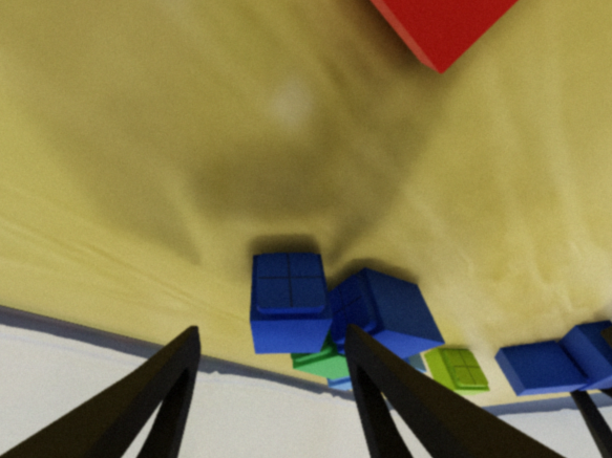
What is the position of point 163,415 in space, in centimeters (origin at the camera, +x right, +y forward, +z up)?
(-4.7, 7.2, -6.1)

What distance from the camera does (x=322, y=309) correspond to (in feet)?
0.312

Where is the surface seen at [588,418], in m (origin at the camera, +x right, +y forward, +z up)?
(0.225, 0.233, -0.156)

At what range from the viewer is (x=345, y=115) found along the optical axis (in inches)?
2.82

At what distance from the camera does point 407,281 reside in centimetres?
14.2

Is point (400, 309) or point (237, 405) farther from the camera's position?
point (237, 405)

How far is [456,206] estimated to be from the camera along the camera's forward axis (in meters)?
0.104

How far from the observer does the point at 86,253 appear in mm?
97

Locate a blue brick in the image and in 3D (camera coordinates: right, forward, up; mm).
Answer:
(280, 326), at (-12, 95, -39)

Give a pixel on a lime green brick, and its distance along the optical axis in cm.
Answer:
(452,364), 21.9 cm

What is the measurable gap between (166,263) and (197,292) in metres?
0.029

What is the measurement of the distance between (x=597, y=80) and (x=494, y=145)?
23 millimetres

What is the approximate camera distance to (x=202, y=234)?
0.097m

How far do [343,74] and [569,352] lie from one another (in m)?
0.293

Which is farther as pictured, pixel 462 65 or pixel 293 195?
pixel 293 195

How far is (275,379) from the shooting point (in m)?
0.268

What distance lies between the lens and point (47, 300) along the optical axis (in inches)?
4.71

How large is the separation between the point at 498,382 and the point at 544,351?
161mm
